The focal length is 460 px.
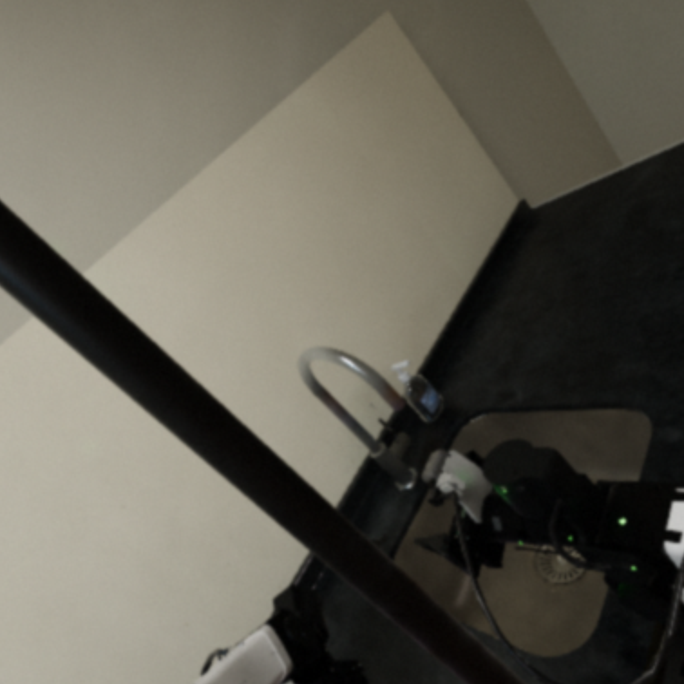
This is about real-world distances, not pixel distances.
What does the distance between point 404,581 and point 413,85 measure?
153.1 centimetres

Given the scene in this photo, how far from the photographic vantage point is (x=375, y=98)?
1.35 m

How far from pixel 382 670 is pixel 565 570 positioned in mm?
402

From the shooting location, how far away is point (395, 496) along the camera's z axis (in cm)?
101.8

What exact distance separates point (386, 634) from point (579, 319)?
29.92 inches

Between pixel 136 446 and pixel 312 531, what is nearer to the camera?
pixel 312 531

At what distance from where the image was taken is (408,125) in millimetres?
1411

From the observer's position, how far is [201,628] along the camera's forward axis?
2.733ft

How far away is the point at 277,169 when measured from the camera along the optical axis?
111.2 centimetres

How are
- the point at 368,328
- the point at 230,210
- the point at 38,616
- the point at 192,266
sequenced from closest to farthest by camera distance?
the point at 38,616
the point at 192,266
the point at 230,210
the point at 368,328

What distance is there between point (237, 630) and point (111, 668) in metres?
0.24

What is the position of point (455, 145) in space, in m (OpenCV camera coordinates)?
(0.336, -0.617, 1.526)

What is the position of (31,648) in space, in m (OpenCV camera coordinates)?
(-0.513, 0.502, 0.671)

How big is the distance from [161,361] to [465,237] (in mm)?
1428

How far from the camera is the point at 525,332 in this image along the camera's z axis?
3.821 ft

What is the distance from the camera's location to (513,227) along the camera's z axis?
1603 mm

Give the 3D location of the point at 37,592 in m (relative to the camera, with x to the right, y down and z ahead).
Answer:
(-0.513, 0.417, 0.688)

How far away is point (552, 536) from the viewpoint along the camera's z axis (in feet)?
1.48

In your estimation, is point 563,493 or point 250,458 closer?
point 250,458

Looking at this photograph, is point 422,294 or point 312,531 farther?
point 422,294

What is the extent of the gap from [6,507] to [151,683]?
411 mm

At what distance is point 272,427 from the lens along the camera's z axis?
99.1 cm

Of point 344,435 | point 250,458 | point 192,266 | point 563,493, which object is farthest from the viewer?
point 344,435
